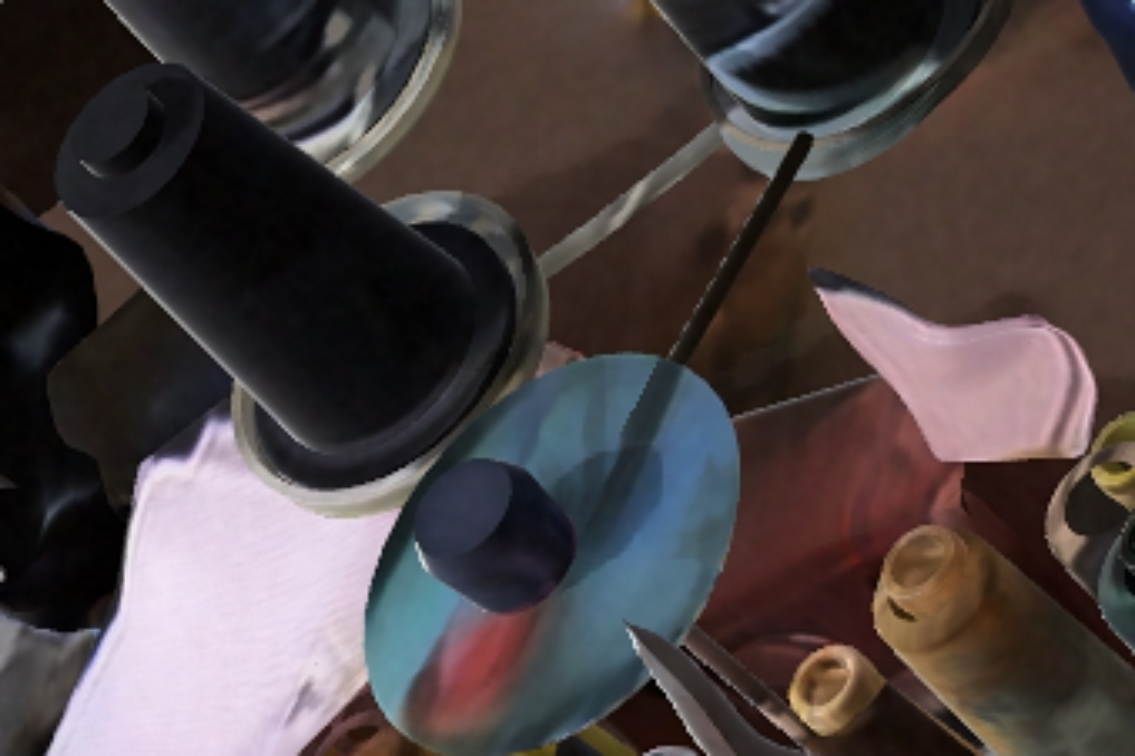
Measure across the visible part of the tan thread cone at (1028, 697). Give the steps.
True size ≈ 4.3 cm
Edge pixels: (984, 742), (1094, 632)
Apparent size = sqrt((1094 - 984)^2 + (742 - 632)^2) = 156 px
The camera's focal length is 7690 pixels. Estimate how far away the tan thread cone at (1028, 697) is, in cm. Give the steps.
Distance = focal length * true size / apparent size = 7690 * 4.3 / 156 = 212.0 cm
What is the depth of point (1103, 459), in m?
2.085
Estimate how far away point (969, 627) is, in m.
2.069
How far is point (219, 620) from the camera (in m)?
2.194
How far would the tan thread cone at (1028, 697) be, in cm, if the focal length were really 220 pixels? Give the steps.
Distance = focal length * true size / apparent size = 220 * 4.3 / 156 = 6.1 cm
